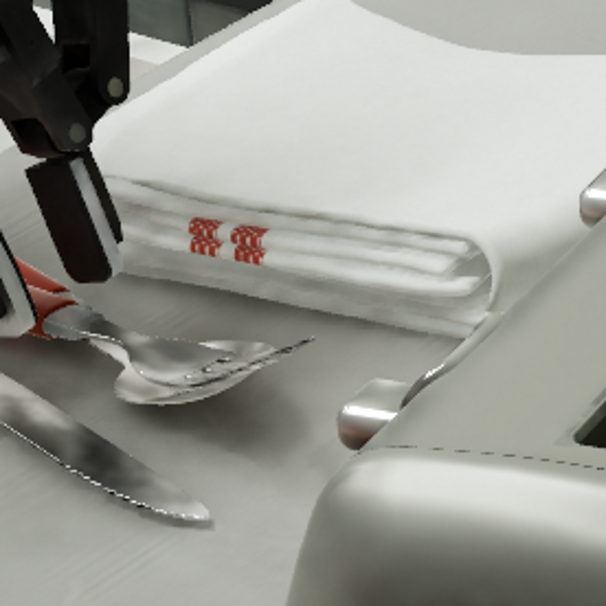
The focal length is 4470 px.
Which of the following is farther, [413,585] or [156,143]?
[156,143]

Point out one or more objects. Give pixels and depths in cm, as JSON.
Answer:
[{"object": "red handled fork", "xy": [211, 367], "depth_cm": 125.6}]

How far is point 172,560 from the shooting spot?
120.6cm

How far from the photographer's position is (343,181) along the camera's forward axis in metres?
1.34

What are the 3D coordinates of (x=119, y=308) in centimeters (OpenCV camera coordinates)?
(-5.5, 0.2, 134.0)

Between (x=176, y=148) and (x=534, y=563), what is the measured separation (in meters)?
0.52

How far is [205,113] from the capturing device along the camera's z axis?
1384 millimetres

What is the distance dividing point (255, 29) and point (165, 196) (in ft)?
0.39

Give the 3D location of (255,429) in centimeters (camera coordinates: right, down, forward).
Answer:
(-1.3, 3.6, 126.7)

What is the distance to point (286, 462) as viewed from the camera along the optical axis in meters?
1.25

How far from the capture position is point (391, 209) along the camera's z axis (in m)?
1.32

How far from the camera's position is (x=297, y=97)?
4.560 ft

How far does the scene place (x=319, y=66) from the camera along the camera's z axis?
4.623ft

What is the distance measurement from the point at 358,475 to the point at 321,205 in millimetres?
443

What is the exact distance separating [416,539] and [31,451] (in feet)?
1.34

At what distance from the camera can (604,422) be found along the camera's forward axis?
2.939 ft
